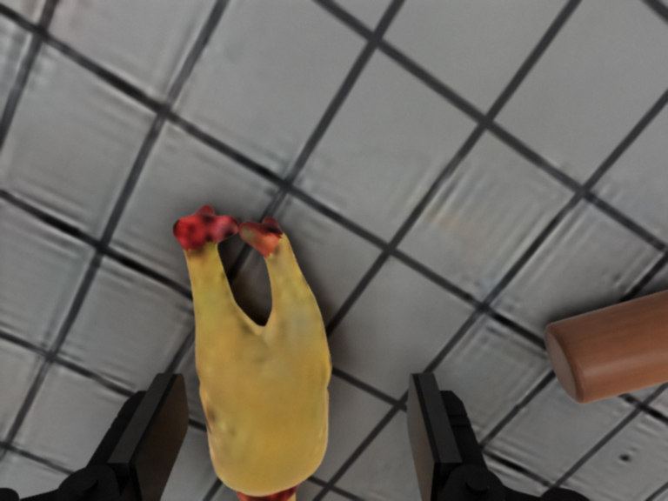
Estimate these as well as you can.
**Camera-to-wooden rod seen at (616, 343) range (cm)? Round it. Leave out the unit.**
14

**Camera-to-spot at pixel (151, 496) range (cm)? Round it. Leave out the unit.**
12

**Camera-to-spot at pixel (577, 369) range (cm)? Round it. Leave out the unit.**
14

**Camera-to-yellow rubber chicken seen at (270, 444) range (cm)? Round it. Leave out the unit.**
14

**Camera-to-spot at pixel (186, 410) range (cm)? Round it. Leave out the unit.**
15

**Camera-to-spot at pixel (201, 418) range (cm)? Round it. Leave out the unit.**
18

